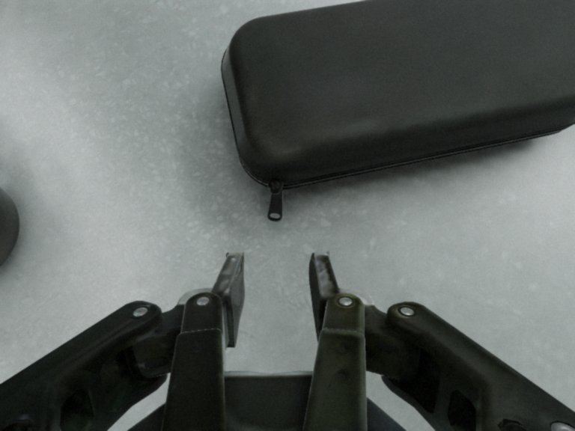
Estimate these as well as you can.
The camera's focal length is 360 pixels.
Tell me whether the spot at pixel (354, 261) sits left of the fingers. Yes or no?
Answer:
No
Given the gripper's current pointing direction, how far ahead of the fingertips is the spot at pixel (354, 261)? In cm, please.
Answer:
7.2
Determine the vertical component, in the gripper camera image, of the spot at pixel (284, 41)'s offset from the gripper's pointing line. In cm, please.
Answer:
up 10.8
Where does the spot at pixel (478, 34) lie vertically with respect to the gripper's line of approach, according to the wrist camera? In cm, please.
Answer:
up 11.2
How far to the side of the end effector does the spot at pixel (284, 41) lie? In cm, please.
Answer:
right 0.3
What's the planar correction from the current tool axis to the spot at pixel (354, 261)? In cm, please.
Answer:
right 4.9; down 2.7
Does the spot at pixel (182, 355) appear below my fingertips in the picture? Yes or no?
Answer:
Yes
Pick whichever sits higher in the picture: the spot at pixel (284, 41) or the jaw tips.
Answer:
The spot at pixel (284, 41)
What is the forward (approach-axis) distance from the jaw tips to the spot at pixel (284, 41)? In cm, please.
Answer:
7.9
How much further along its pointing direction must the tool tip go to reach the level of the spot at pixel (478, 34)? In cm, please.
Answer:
8.7
